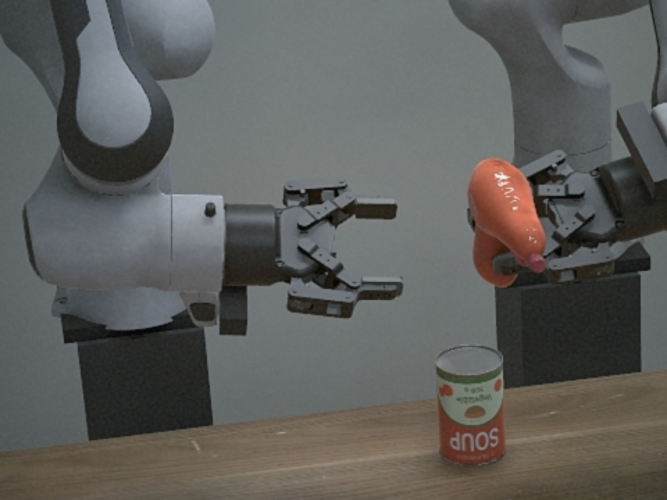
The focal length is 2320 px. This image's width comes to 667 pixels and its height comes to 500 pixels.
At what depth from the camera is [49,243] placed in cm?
205.1

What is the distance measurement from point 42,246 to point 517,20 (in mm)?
685

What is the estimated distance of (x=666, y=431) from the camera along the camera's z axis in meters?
2.293

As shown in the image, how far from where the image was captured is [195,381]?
2599mm

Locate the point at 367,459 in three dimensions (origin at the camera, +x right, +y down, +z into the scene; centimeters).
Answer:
(3.3, 20.6, 227.9)

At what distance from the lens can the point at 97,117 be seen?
1.982m

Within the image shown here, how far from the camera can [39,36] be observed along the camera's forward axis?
2474mm

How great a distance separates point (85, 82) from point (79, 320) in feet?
2.063

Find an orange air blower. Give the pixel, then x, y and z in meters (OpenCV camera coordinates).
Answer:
(500, 199), at (0.147, -0.044, 2.029)

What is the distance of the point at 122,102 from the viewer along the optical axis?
1.987 m

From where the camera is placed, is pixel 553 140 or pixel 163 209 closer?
pixel 163 209

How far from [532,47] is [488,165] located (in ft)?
1.602

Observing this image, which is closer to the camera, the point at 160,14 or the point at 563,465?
the point at 563,465

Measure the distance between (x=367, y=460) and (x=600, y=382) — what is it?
280 mm

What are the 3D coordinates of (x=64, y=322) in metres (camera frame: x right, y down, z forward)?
(-0.298, 0.081, 2.577)

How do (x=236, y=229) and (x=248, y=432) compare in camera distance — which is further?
(x=248, y=432)

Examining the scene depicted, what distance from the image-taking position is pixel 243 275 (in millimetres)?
2081

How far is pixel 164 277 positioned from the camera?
6.786 ft
